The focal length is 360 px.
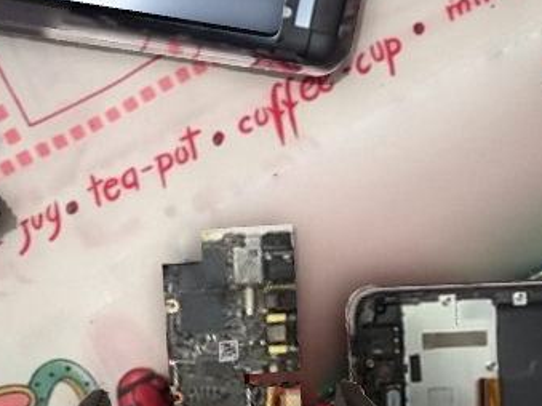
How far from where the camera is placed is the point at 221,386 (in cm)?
11.2

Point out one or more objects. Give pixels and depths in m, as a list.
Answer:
- circuit board (232,315): 0.113 m

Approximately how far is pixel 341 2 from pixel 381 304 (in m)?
0.10

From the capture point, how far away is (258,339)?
114 millimetres

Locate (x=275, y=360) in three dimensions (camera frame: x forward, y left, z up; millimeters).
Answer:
(114, -1, -50)

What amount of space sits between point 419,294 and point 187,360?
0.249 feet

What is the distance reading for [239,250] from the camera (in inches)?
4.45

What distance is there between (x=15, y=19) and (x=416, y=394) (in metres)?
0.17

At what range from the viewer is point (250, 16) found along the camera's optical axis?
0.367 feet

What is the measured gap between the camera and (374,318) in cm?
11.9

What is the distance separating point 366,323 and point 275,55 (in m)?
0.09

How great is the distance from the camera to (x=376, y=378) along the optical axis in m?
0.12

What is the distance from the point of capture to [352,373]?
0.12 m

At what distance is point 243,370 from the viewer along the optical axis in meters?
0.11

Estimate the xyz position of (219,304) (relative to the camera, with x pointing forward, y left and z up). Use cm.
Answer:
(11.2, 1.6, -3.2)
